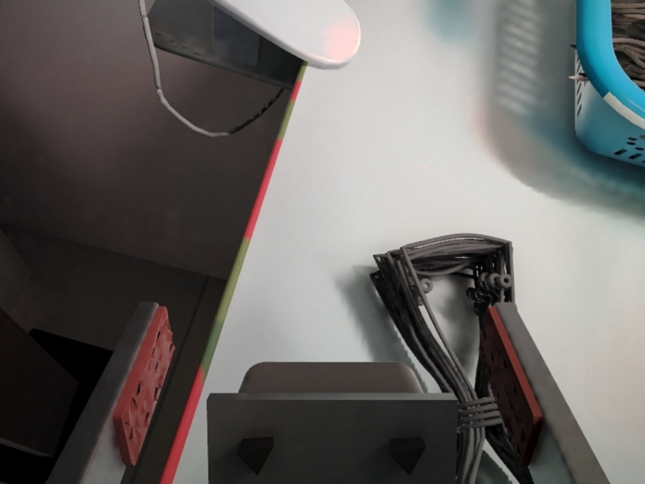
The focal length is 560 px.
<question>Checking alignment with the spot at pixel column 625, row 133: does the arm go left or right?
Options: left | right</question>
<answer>right</answer>
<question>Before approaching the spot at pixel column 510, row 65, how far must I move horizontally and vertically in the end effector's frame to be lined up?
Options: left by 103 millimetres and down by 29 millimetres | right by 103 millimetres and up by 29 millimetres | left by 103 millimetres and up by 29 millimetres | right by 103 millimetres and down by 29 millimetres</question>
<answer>right by 103 millimetres and up by 29 millimetres</answer>
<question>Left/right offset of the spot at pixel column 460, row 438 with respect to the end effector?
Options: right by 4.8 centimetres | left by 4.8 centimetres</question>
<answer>right by 4.8 centimetres</answer>
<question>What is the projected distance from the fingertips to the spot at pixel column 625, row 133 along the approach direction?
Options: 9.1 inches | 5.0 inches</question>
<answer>5.0 inches</answer>
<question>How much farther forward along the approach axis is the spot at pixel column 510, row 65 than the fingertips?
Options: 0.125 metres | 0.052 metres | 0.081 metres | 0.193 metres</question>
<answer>0.193 metres</answer>
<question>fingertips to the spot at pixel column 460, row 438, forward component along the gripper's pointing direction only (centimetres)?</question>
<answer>1.3 centimetres</answer>
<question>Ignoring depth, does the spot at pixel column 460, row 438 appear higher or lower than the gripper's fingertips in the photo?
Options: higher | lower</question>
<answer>lower</answer>
